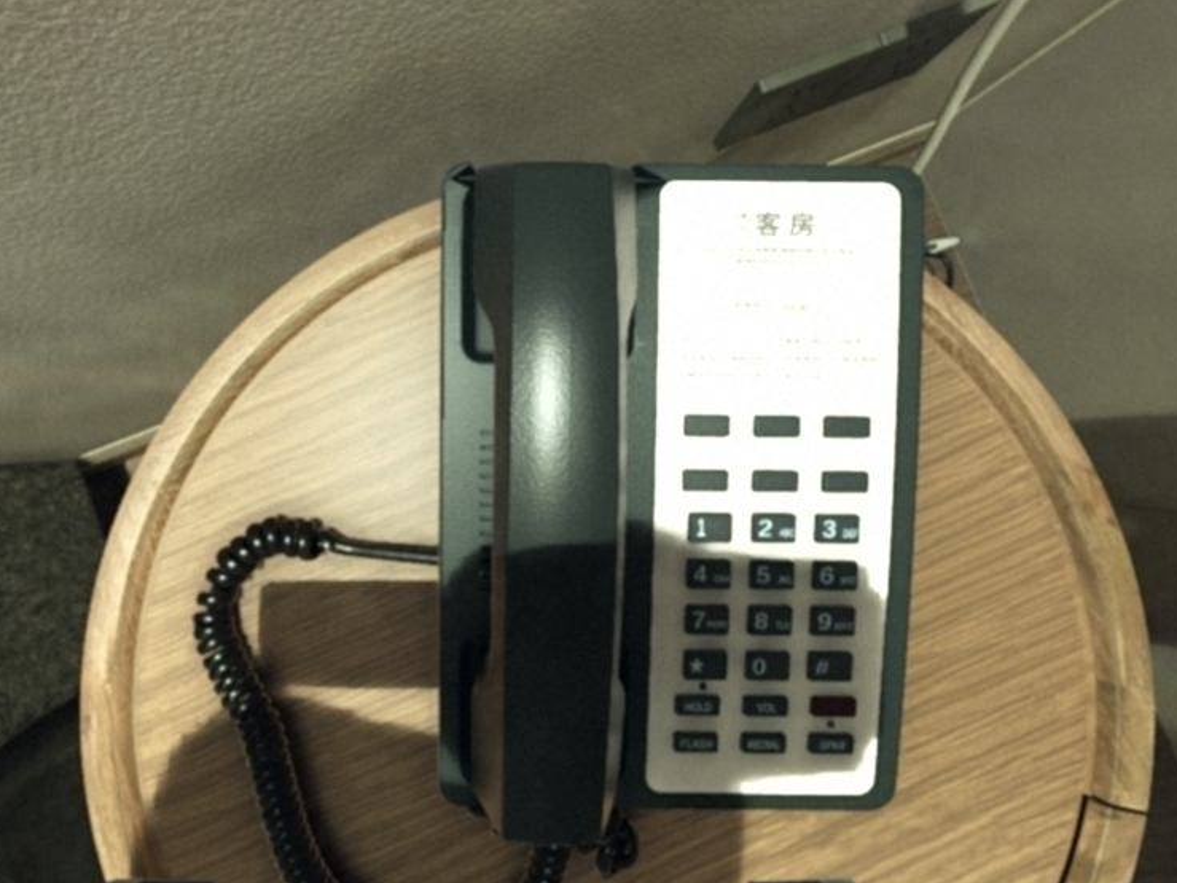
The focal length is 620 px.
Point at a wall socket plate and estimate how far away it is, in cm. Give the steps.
Pixel: (889, 50)
Opposite edges: (728, 119), (977, 21)
Span in the image = sqrt((977 - 728)**2 + (119 - 21)**2) = 268 px
Physical span ~ 17.9 cm
Depth = focal length * physical span / span in the image = 620 * 17.9 / 268 = 41.4 cm
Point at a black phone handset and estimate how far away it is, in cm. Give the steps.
Pixel: (555, 668)
Opposite edges: (552, 845), (555, 159)
Span in the image = sqrt((555 - 552)**2 + (845 - 159)**2) = 686 px
Physical span ~ 18.7 cm
Depth = focal length * physical span / span in the image = 620 * 18.7 / 686 = 16.9 cm
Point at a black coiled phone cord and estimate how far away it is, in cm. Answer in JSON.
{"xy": [282, 807], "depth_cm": 21.8}
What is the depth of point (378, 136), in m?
0.290
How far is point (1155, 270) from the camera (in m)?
0.581
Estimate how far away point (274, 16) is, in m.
0.197
